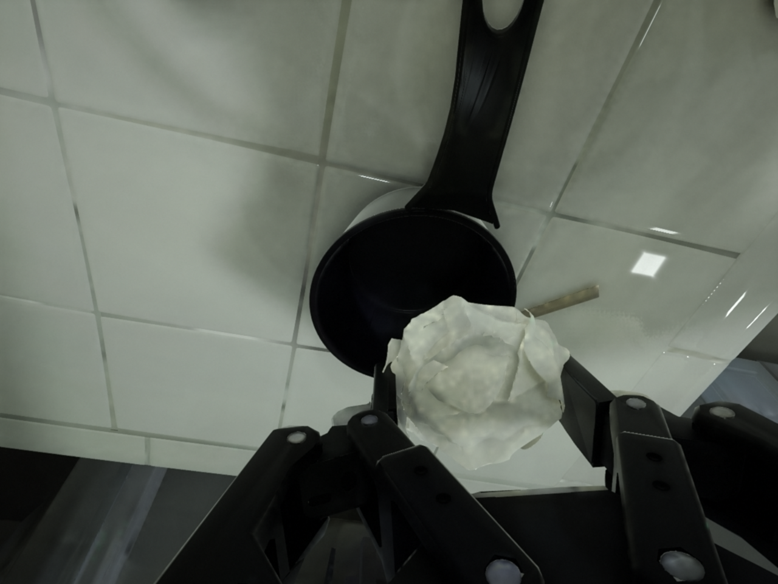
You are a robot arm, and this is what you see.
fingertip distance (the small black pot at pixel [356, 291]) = 3.5 inches
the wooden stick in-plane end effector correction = right: 2.8 inches / up: 0.4 inches
